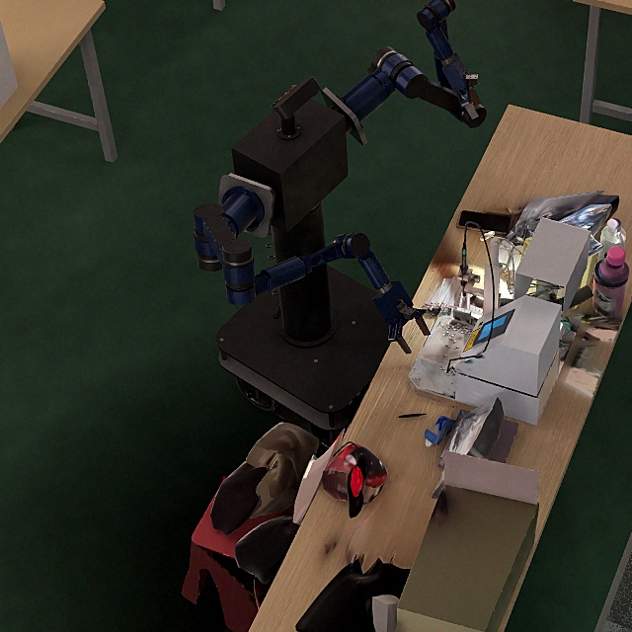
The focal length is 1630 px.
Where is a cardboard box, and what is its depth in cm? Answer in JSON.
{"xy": [473, 495], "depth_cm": 416.4}
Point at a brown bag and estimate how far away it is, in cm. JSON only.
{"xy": [289, 468], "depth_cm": 460.9}
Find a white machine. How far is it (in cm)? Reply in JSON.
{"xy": [510, 370], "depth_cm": 438.6}
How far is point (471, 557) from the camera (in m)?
4.049
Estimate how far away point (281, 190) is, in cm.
455.5
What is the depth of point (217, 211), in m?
4.364
